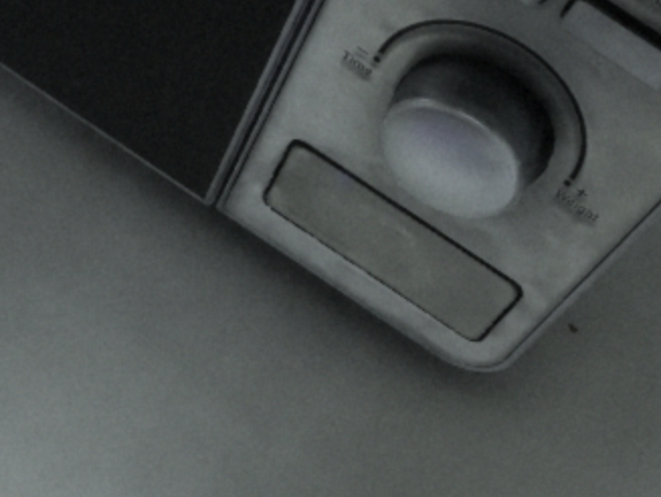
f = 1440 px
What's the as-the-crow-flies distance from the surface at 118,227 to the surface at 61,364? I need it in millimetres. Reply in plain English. approx 40 mm
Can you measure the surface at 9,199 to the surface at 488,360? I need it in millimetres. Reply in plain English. Around 120 mm.
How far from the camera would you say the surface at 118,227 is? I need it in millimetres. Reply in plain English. The depth is 348 mm.
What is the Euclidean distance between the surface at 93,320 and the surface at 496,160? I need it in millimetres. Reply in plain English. 111 mm or so.
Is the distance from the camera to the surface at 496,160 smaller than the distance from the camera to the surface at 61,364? Yes
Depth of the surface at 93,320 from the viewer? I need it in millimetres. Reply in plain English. 334 mm, roughly.
